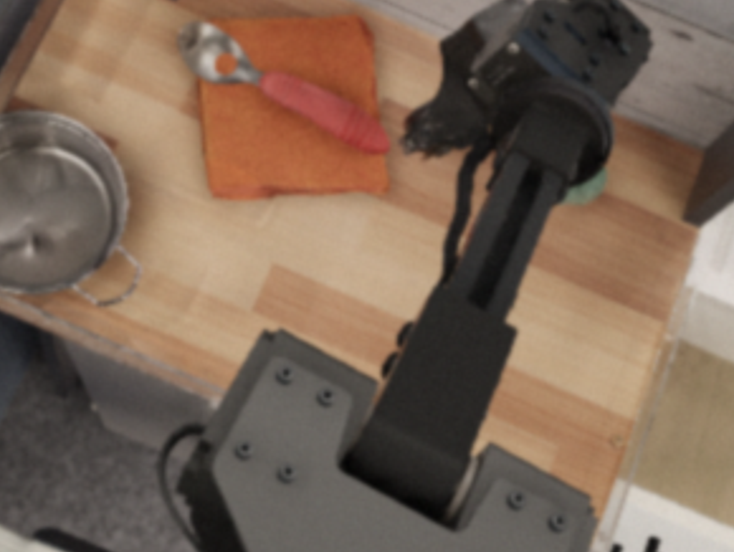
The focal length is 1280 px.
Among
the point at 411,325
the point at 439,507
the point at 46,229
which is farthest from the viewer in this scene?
the point at 46,229

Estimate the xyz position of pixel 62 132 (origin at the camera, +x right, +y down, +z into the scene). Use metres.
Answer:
(-0.169, -0.079, 0.705)

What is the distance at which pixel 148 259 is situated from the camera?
71.4cm

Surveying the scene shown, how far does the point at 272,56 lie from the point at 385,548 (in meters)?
0.473

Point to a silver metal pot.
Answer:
[21,173]

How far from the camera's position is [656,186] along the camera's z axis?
0.767 m

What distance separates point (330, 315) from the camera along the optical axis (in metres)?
0.719

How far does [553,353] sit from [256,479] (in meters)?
0.435

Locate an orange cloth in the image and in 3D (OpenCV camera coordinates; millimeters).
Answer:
(241, 155), at (-71, -68, 726)

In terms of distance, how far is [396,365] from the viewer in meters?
0.354

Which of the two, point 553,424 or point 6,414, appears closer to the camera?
point 553,424

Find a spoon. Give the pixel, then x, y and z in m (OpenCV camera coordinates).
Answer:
[342, 115], at (-0.014, -0.092, 0.729)

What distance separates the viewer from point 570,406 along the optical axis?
2.377 feet

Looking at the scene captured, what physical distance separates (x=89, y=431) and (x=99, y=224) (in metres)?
0.604

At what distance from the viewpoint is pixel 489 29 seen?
0.593 metres

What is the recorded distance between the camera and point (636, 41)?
51.7 centimetres

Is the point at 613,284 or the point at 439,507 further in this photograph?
the point at 613,284

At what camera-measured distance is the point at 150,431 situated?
1140mm

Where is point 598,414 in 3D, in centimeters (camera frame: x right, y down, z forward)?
(13.0, 7.7, 72.6)

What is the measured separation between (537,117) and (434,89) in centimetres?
31.0
